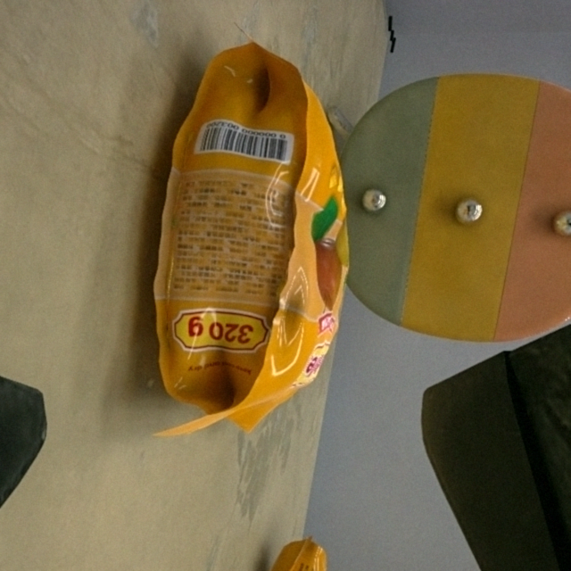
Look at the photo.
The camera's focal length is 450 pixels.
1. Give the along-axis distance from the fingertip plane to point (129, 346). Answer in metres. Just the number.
0.081
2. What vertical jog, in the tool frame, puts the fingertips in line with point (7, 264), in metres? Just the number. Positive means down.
-0.014
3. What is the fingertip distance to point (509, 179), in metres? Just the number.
0.353
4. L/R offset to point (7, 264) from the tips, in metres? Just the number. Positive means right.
-0.069
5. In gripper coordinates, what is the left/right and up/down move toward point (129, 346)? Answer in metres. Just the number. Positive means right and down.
-0.055, 0.038
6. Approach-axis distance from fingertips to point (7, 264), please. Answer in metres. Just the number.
0.036
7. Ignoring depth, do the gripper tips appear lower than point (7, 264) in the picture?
yes
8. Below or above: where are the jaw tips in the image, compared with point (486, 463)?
above
